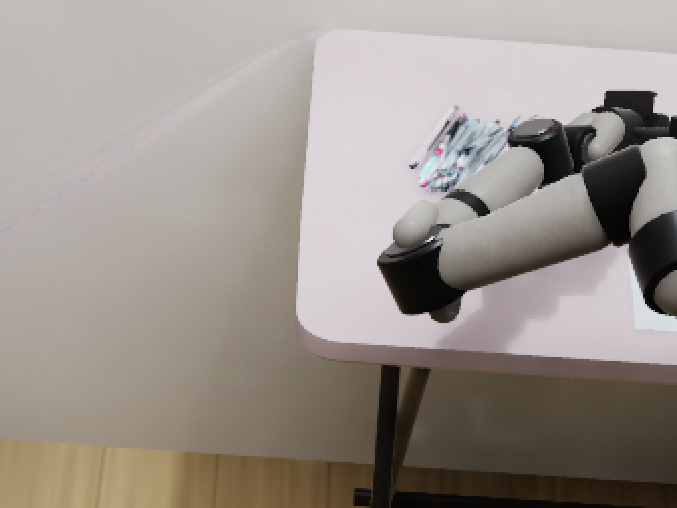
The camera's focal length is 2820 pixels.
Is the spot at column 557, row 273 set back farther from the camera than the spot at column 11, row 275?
Nope.

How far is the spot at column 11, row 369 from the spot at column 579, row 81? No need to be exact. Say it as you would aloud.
Three feet.

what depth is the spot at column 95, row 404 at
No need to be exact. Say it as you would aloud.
Thirteen feet.

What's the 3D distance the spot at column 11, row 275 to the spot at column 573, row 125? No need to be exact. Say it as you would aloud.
Three feet.

